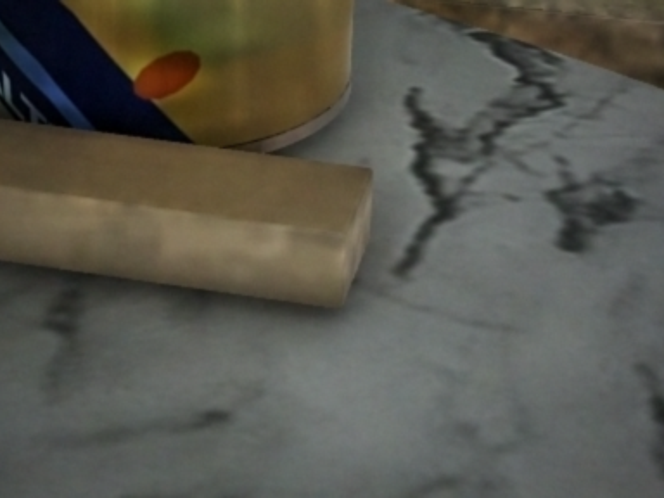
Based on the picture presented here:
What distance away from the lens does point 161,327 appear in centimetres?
31.2

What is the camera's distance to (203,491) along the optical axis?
27.4cm

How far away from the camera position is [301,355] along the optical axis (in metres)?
0.307

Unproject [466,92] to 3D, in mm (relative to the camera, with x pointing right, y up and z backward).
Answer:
(28, 33, -399)

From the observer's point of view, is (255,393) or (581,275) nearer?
(255,393)

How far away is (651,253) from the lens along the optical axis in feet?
1.119

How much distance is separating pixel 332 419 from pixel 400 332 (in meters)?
0.028

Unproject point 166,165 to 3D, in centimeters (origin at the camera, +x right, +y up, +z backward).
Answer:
(-2.9, 1.5, -33.0)

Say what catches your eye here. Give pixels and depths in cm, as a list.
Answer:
- brown block (284,210): 31.7 cm

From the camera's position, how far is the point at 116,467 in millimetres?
278

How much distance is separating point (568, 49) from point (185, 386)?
252 millimetres

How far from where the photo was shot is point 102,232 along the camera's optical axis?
320mm

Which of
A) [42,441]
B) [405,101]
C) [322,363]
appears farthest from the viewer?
[405,101]

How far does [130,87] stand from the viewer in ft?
1.153

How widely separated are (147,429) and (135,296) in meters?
0.039

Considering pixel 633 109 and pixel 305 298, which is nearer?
pixel 305 298

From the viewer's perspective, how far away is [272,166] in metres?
0.331

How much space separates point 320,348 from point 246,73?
0.070m
